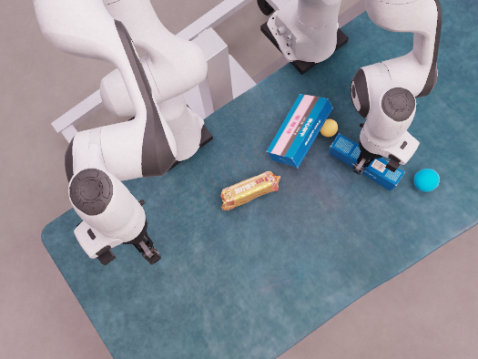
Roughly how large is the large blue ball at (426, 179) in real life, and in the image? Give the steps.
Physical size ≈ 6.2 cm
Opposite edges: (426, 168), (426, 192)
Apparent size = 192 - 168 = 24 px
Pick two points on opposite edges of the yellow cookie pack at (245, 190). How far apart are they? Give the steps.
Physical size ≈ 17.5 cm
Opposite edges: (222, 200), (281, 177)
Apparent size = sqrt((281 - 222)^2 + (200 - 177)^2) = 63 px
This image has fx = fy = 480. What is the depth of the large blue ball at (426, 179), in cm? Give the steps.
Depth = focal length * physical size / apparent size = 480 * 6.2 / 24 = 124.0 cm
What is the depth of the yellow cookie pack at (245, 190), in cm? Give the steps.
Depth = focal length * physical size / apparent size = 480 * 17.5 / 63 = 133.3 cm
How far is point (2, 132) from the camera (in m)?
2.372
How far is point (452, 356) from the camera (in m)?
1.846
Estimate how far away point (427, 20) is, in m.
0.898
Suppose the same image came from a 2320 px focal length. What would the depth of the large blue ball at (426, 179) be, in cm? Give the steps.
Depth = focal length * physical size / apparent size = 2320 * 6.2 / 24 = 599.3 cm
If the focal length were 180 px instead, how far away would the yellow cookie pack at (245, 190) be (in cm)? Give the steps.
Depth = focal length * physical size / apparent size = 180 * 17.5 / 63 = 50.0 cm
